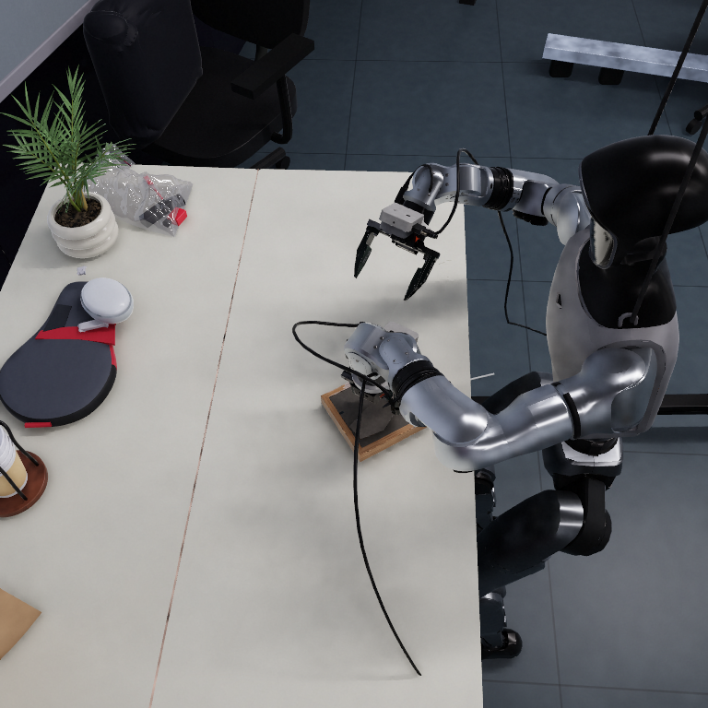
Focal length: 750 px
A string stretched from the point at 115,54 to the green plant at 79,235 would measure 0.74 metres.
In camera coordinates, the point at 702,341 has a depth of 2.22 metres.
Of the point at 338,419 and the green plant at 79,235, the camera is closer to the point at 338,419.
